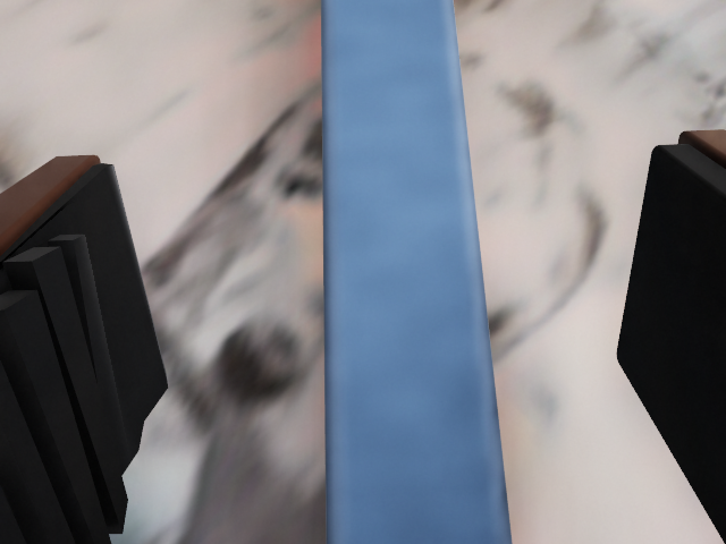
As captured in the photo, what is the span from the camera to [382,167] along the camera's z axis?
0.070m

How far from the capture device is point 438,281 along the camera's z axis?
65mm

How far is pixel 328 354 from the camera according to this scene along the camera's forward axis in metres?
0.064

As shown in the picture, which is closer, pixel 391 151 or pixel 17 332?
pixel 17 332

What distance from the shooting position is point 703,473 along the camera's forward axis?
0.180 feet

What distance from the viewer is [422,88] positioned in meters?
0.074

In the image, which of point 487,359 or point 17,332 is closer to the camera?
point 17,332

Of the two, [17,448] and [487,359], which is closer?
[17,448]

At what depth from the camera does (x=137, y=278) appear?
0.218 ft

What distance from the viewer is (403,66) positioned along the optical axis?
7.5 cm

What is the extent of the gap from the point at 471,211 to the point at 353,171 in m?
0.013

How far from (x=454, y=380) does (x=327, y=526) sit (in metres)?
0.017

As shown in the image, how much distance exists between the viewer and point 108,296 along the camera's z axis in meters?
0.059

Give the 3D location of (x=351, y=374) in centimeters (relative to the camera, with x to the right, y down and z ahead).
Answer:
(-0.1, 1.0, 6.2)

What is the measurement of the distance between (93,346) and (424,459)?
30 millimetres

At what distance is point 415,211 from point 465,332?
14 mm

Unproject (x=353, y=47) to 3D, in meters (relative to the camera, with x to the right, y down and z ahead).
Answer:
(-0.001, -0.026, 0.077)
